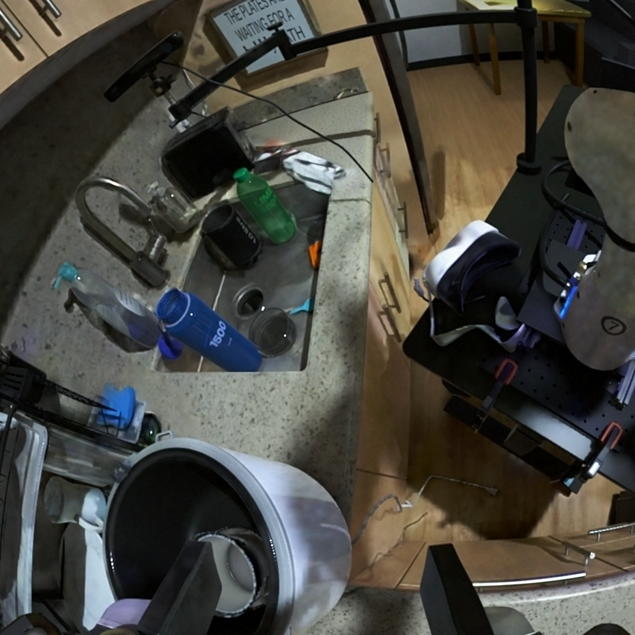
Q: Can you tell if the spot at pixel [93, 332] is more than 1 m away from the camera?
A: No.
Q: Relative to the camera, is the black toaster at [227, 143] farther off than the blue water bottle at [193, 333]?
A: Yes.
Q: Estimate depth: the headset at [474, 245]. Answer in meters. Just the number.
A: 0.554
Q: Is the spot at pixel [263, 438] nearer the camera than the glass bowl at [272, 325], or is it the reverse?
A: spot at pixel [263, 438]
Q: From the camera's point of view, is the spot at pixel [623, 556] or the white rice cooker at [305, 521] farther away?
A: spot at pixel [623, 556]
